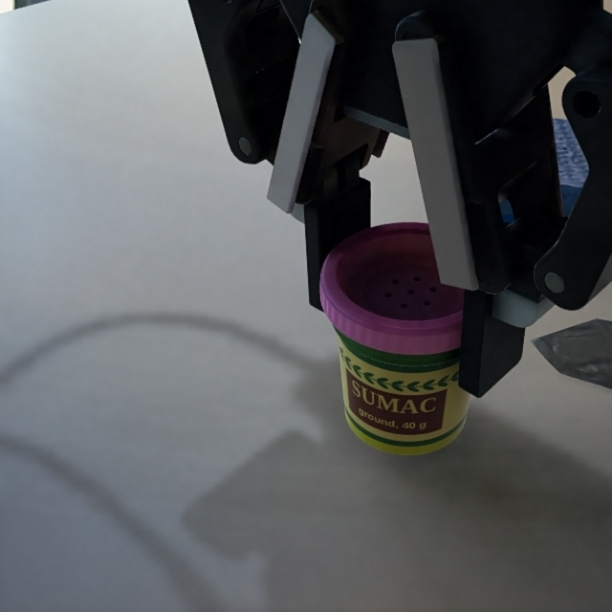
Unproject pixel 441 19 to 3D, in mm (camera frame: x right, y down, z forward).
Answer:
(28, -60, 196)

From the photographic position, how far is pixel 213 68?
0.26 meters

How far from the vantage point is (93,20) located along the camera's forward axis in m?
0.62

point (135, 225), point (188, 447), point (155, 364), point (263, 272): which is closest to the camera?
point (188, 447)

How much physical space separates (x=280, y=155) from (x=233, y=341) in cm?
11.8

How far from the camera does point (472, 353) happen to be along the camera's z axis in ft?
0.80

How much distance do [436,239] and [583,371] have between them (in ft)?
0.43

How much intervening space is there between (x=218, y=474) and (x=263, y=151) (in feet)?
0.34

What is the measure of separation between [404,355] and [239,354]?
0.10 metres

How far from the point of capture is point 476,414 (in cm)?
31.2

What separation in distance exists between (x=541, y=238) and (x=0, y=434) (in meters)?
0.20

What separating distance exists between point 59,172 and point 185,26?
189 millimetres

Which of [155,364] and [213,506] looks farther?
[155,364]

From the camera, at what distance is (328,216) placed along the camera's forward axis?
0.26 metres

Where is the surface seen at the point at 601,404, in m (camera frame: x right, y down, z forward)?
(0.099, 0.033, 0.313)

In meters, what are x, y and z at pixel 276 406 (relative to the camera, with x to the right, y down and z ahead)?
(-0.010, 0.034, 0.320)

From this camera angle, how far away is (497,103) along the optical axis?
20.0 centimetres

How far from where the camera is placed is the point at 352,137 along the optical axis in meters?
0.25

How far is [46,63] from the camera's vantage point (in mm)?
566

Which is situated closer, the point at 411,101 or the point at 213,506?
the point at 411,101

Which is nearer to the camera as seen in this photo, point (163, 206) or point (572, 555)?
point (572, 555)

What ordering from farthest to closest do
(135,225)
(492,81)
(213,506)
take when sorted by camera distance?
(135,225), (213,506), (492,81)

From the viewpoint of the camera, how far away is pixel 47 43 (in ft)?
1.94
